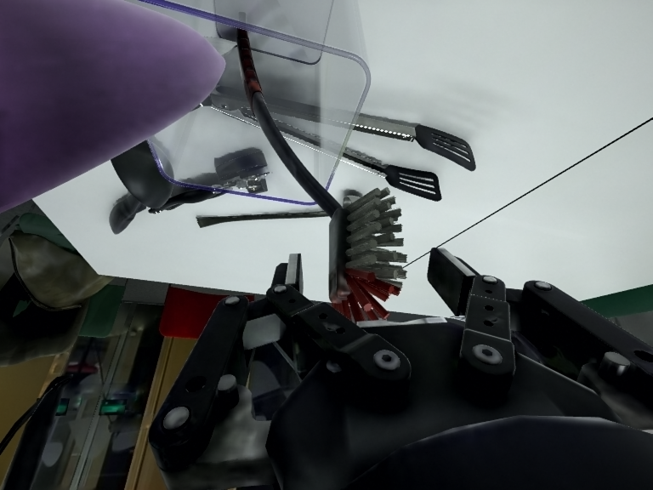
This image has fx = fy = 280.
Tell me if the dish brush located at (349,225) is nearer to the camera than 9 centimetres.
no
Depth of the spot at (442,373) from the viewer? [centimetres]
7.5
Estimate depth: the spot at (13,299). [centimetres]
117.6
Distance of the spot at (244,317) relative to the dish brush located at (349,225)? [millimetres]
87
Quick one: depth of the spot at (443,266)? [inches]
5.7
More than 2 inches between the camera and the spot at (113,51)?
no
